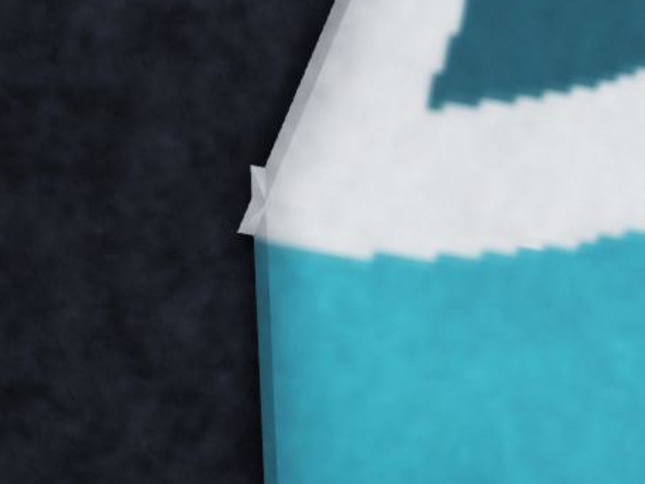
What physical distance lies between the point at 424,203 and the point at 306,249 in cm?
1.2

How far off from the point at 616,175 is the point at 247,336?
0.128 ft

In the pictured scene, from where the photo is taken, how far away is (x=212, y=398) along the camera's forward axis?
0.370 ft

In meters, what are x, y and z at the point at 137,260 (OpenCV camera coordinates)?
(-0.018, 0.002, 0.111)

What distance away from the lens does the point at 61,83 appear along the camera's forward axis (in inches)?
4.25

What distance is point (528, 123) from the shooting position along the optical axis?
0.356 ft

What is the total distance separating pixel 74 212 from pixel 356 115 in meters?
0.028

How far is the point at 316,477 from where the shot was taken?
0.362ft

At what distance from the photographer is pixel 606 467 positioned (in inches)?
4.45

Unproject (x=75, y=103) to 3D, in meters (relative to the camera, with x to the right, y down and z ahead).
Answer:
(-0.023, -0.013, 0.108)

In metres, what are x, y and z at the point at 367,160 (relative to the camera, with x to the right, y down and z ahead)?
(0.004, -0.008, 0.107)

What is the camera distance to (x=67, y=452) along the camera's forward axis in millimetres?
112

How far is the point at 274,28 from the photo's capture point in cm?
10.9

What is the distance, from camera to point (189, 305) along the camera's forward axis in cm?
11.1

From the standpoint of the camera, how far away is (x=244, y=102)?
0.110m

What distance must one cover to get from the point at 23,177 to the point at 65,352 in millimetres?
17
